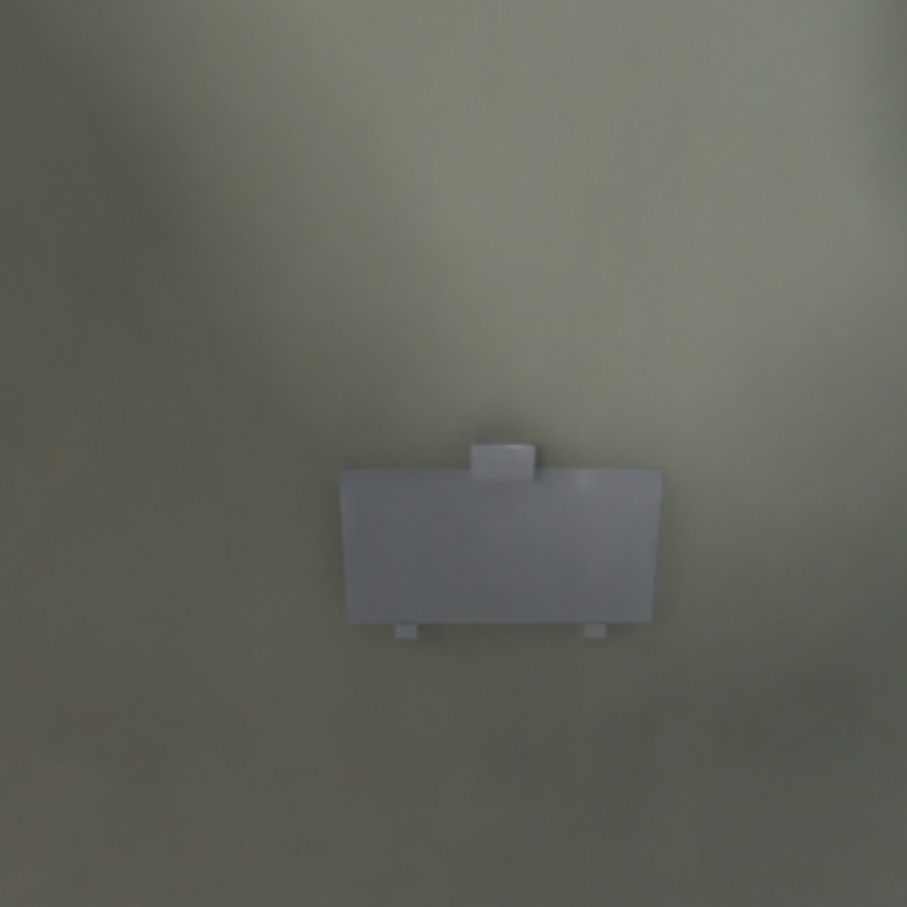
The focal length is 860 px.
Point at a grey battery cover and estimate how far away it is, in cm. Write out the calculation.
Position in the image: (397, 522)
Edges: (343, 537), (658, 537)
Size in the image = 658 - 343 = 315 px
Real size ≈ 5.8 cm
Depth = focal length * real size / size in the image = 860 * 5.8 / 315 = 15.8 cm
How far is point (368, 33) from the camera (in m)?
0.13
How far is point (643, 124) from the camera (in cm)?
13.4
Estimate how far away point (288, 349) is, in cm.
14.5
